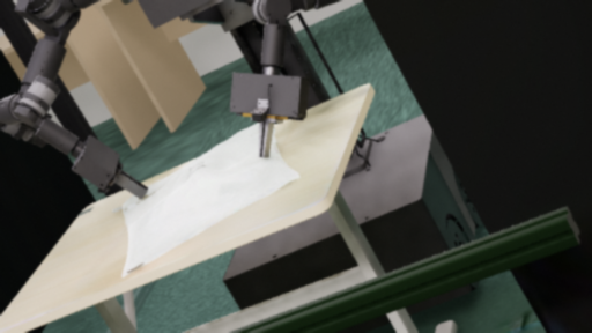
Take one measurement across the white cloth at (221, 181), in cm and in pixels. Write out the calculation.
Physical size ≈ 35.9 cm
Edge pixels: (128, 234), (278, 150)
Apparent size = √((278 - 128)² + (234 - 150)²) = 172 px
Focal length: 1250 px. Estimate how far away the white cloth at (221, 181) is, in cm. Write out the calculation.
Depth = focal length · physical size / apparent size = 1250 · 35.9 / 172 = 260.9 cm
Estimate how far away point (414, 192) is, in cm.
292.8
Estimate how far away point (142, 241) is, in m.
2.509
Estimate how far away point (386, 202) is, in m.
2.958
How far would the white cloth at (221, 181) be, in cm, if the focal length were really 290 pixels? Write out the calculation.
Depth = focal length · physical size / apparent size = 290 · 35.9 / 172 = 60.5 cm
